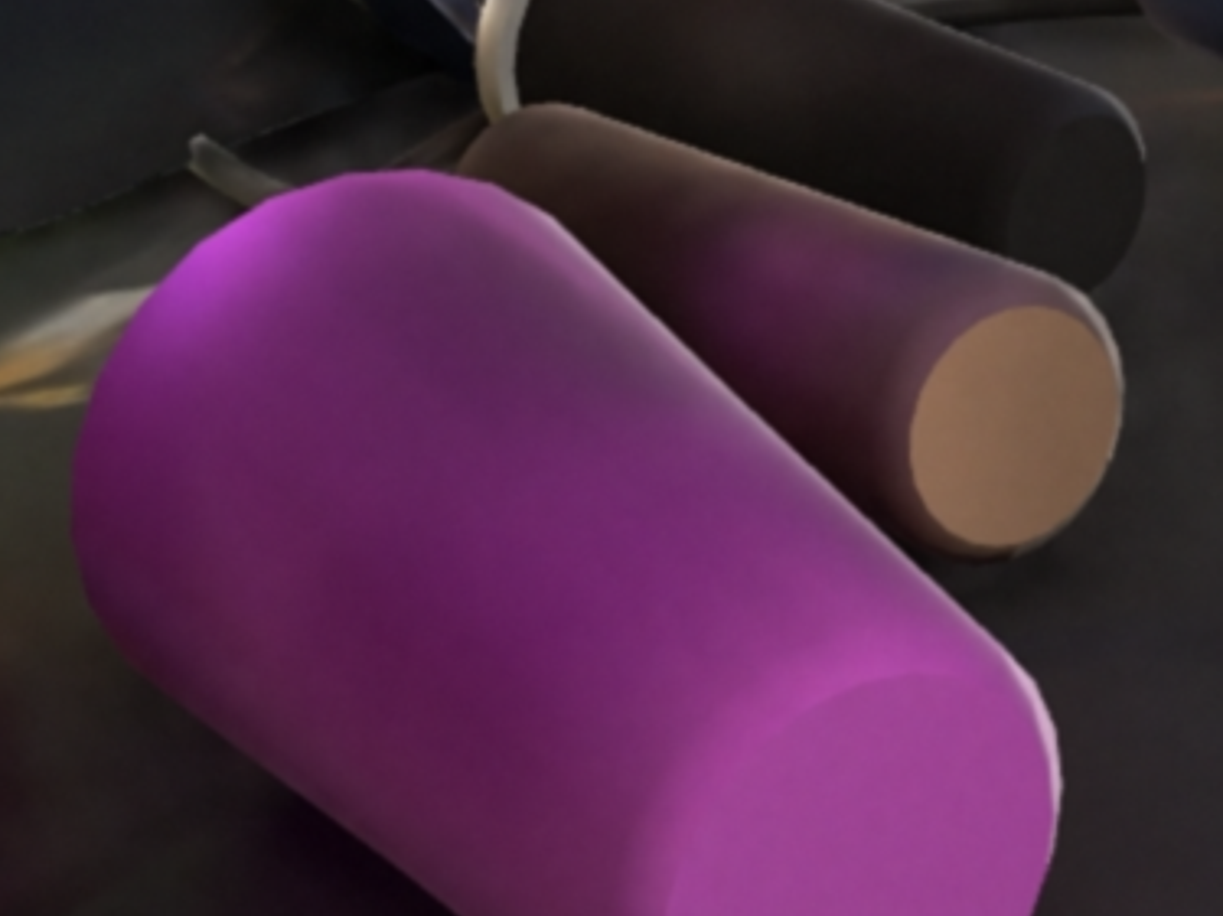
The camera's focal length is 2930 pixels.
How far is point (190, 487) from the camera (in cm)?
24.9
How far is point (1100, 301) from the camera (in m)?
0.39
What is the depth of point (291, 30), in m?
0.53
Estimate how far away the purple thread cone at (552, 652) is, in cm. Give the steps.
Real size ~ 4.6 cm
Opposite edges: (371, 847), (765, 424)
Apparent size = sqrt((765 - 371)**2 + (847 - 424)**2) = 578 px
Distance from the camera = focal length * real size / apparent size = 2930 * 4.6 / 578 = 23.3 cm
